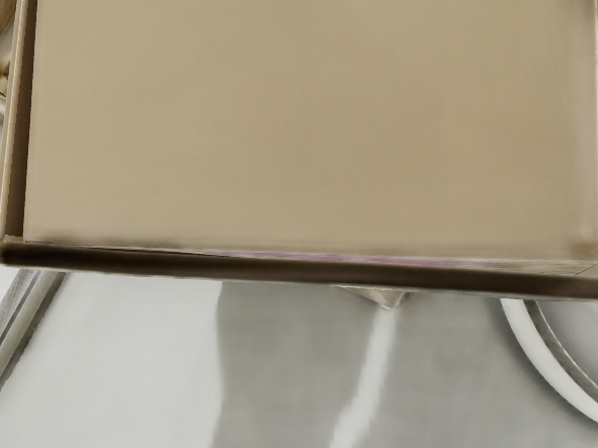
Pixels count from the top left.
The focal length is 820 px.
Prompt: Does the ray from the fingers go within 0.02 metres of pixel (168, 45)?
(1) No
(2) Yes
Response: (1) No

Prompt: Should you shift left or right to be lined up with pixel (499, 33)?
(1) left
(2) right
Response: (2) right

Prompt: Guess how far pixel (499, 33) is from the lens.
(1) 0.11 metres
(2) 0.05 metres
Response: (1) 0.11 metres

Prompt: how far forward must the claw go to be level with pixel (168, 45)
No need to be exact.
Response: 0.02 metres

